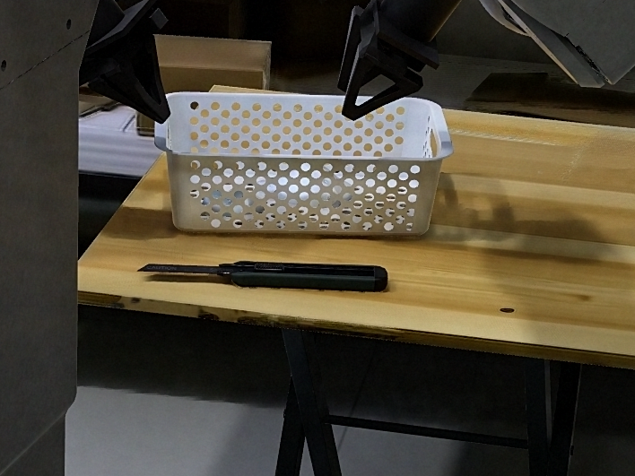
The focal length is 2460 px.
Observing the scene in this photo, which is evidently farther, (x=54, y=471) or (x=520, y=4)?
(x=54, y=471)

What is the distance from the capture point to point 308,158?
2310 millimetres

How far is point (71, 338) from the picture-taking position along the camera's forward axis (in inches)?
73.02

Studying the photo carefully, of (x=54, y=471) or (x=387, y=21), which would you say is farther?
(x=387, y=21)

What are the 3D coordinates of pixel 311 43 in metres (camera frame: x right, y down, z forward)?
(-0.007, -0.247, 3.131)

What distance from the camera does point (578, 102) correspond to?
2.951 metres

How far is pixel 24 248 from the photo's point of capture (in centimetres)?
174.6

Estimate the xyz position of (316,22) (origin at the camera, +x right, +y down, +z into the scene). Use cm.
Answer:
(-0.2, -27.3, 312.2)

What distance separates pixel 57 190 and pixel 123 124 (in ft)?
3.623

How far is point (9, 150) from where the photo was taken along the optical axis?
5.557ft

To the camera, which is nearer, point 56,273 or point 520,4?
point 520,4

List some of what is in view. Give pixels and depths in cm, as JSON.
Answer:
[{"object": "black utility knife", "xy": [373, 277], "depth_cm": 223.9}, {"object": "white perforated basket", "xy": [419, 165], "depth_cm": 232.4}]

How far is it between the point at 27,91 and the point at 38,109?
25 millimetres

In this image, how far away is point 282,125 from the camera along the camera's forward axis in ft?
8.131

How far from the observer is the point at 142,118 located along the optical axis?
2.867 metres

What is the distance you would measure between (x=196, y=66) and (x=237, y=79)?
0.049 meters

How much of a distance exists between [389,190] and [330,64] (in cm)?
81.0

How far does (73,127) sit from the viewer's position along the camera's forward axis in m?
1.794
